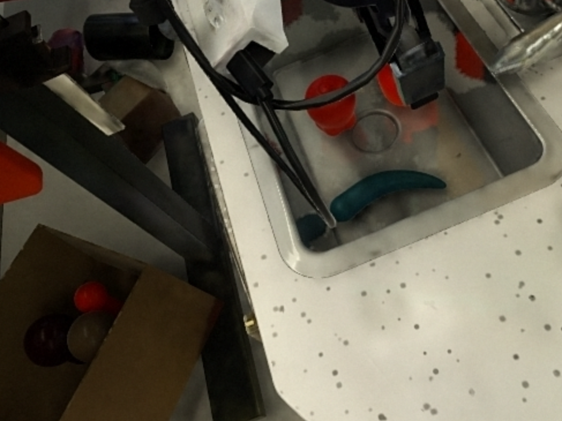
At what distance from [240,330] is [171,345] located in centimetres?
10.6

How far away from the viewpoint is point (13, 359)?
941 millimetres

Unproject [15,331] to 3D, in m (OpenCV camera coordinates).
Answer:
(-0.433, 0.196, 0.928)

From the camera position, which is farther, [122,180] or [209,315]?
[209,315]

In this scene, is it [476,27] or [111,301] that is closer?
[476,27]

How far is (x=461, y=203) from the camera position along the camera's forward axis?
297mm

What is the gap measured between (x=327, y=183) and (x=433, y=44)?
152mm

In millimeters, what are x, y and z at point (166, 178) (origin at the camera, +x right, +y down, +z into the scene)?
(-230, -69, 1090)

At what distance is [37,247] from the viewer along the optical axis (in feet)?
2.997

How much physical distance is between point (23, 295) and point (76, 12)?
85.5 cm

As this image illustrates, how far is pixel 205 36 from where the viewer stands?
0.827 ft

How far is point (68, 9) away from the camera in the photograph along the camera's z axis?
1.439 metres

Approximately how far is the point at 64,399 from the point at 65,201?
399mm

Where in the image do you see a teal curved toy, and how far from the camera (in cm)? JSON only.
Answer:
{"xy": [346, 211], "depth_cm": 37.3}

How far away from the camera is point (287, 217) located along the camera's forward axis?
32.6 centimetres

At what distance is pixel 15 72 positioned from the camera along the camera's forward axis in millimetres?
359

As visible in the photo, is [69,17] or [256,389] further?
[69,17]

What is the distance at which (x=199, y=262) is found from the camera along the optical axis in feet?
3.010
